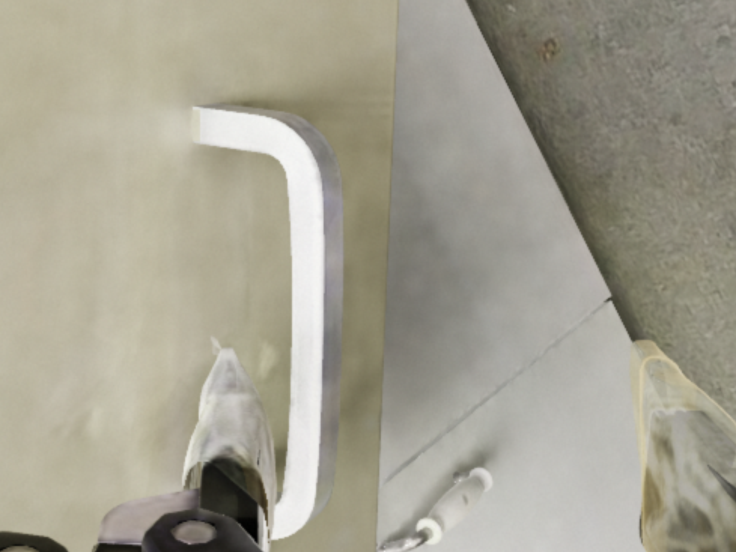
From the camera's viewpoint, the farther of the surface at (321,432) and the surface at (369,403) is the surface at (369,403).
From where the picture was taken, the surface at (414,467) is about 31.3 in away.
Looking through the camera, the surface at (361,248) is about 11.9 in away.
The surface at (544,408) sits 39.5 in from the camera.
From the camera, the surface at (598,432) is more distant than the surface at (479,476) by 11.1 in.
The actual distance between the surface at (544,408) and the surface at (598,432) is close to 4.0 in.
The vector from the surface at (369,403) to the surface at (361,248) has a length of 1.9 in.
